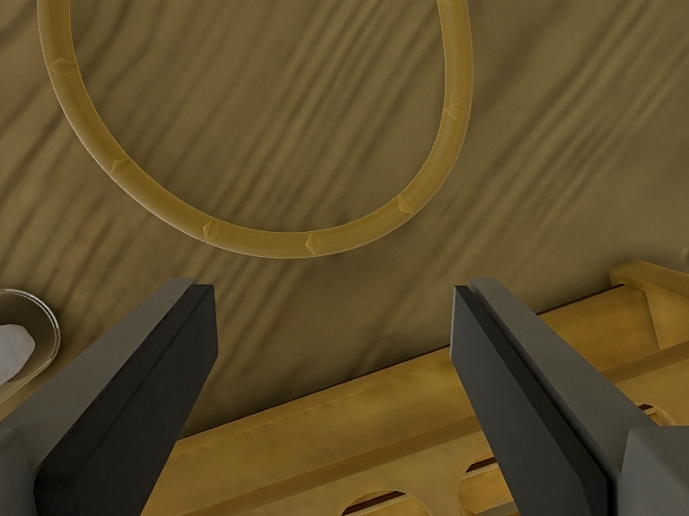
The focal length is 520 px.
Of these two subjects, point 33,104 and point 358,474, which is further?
point 33,104

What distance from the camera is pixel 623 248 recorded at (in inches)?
7.68

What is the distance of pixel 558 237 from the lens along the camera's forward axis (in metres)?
0.193

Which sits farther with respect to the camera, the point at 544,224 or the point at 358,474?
the point at 544,224

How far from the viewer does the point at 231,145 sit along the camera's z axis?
0.588 ft

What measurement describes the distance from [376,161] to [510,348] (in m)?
0.131

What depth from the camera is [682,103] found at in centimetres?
18.6

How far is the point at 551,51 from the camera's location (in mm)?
180

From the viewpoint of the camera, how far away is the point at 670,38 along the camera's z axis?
7.14 inches

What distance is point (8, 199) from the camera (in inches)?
7.00

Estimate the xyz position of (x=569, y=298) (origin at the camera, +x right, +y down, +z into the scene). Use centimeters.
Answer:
(8.5, 1.5, 19.8)

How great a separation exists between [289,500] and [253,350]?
63mm

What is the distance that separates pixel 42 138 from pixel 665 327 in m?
0.215

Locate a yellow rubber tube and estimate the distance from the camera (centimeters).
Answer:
(384, 220), 17.7 centimeters

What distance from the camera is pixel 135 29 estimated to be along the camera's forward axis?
170mm

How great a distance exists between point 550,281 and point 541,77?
7.3 cm

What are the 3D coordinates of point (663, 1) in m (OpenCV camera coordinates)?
(0.109, -0.088, 0.179)

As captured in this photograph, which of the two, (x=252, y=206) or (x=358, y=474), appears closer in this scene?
(x=358, y=474)
